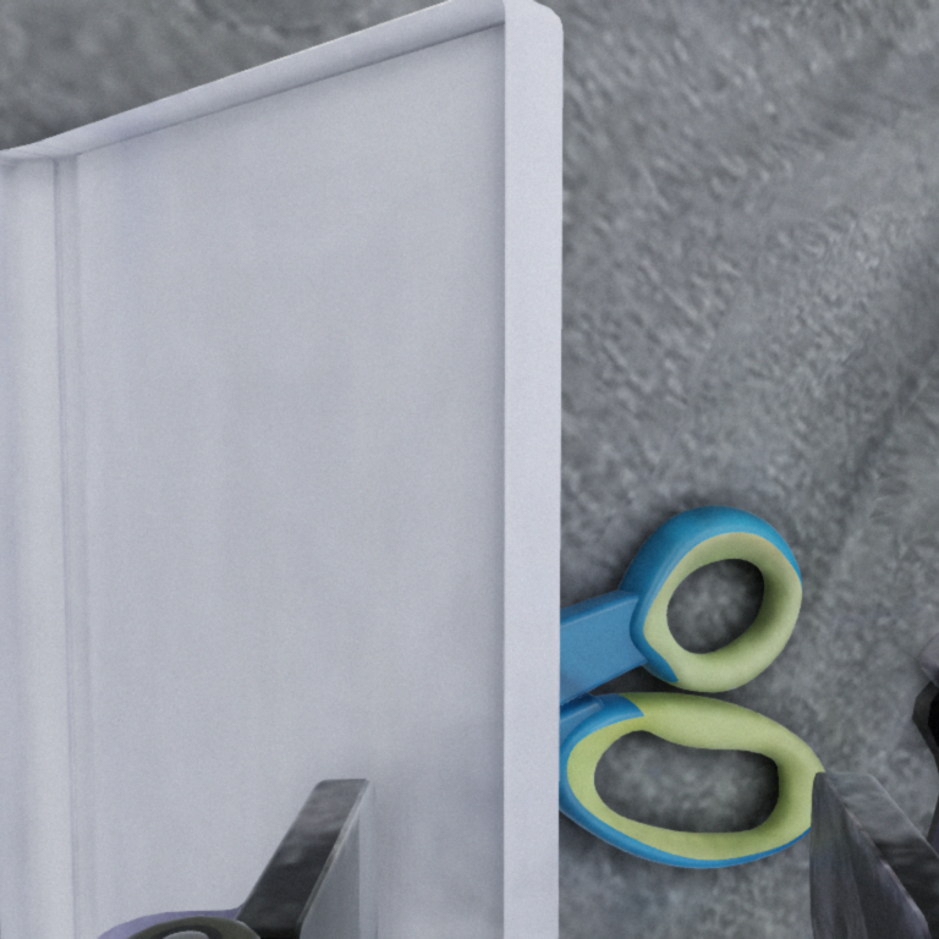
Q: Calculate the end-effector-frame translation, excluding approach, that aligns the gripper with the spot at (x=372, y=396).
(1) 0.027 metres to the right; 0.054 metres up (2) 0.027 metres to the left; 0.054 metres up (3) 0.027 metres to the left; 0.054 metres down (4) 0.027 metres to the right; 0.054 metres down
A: (2)
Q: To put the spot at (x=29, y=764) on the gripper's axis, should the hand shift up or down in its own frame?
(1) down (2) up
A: (1)
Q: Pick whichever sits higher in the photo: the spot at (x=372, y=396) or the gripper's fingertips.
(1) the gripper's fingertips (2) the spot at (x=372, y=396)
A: (2)
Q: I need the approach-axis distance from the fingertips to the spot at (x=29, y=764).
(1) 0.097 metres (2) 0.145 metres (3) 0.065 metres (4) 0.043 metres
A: (3)
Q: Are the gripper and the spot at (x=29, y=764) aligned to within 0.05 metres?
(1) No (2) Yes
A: (1)
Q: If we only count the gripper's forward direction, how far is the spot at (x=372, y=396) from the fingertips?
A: 0.008 metres
